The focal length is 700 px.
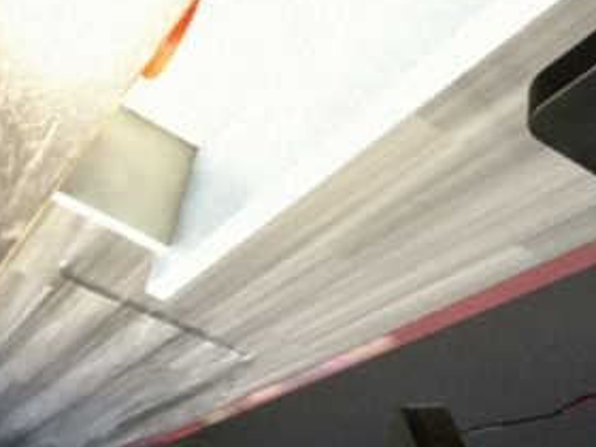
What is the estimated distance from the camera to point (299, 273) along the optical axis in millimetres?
1946

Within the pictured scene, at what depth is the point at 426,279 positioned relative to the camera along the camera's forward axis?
6.284 feet

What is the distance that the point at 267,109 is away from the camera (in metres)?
0.529

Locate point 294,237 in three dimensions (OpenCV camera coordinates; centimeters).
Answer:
(-2.2, 4.0, 182.3)

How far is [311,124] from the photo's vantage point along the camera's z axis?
0.447 meters

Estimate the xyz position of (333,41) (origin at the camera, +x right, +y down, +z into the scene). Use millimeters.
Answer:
(17, -116, 486)

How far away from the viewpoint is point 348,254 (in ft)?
6.102

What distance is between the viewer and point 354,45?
454 millimetres

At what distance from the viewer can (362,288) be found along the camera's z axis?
1.973 meters

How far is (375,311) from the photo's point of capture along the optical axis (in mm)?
2058

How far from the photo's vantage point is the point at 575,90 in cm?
44.4

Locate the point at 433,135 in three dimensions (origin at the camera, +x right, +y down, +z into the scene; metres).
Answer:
(0.251, -0.168, 1.527)
